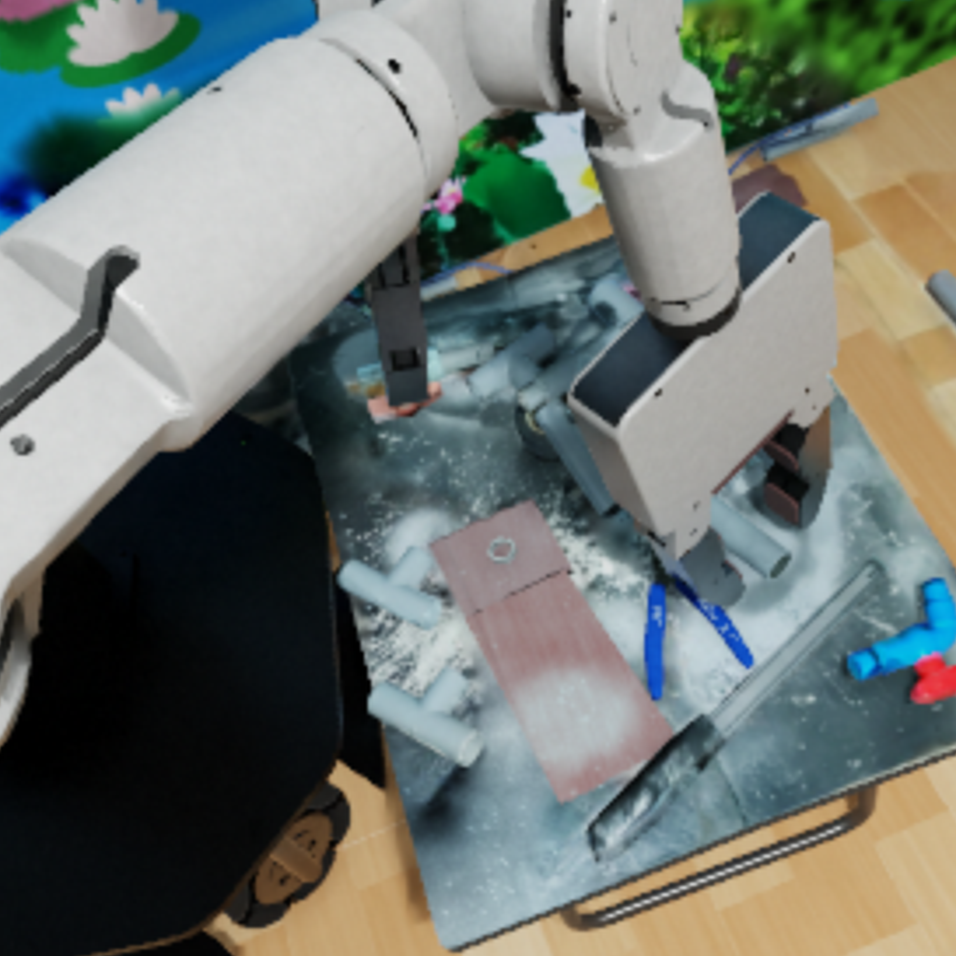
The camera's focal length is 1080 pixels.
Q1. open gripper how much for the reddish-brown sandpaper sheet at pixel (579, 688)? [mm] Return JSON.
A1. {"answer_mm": 87}

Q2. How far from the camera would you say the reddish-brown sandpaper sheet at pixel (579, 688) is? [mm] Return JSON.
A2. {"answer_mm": 769}

